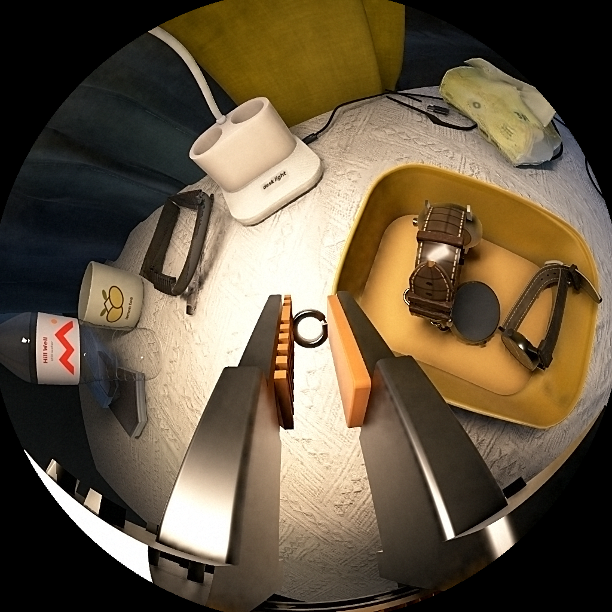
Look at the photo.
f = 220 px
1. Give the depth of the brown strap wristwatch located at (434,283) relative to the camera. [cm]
Approximately 7.2 cm
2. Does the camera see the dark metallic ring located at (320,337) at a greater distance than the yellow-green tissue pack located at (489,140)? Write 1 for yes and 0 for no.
0
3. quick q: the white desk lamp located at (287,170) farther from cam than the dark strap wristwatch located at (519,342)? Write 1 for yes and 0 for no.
1
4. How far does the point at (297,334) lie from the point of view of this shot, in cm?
Approximately 7.1 cm
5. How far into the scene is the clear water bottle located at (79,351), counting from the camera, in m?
Approximately 0.114 m
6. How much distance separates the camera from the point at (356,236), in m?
Approximately 0.104 m
